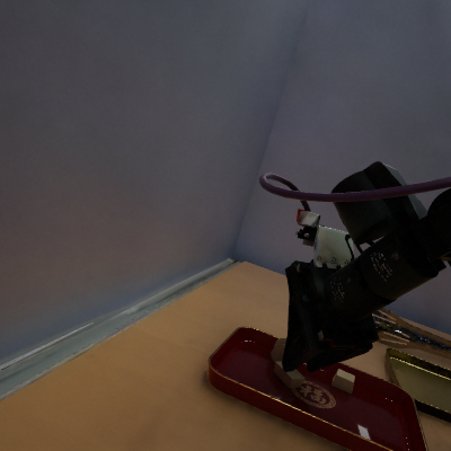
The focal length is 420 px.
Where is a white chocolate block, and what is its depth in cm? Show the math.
Pixel: (293, 376)
Endpoints: (276, 361), (300, 386)
Apparent size = √((300 − 276)² + (386 − 361)²) = 35 px
Real size ≈ 4.0 cm
Depth = focal length × real size ÷ apparent size = 420 × 4.0 ÷ 35 = 48.0 cm
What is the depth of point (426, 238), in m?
0.360
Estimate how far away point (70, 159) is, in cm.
40.0
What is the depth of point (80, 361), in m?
0.426
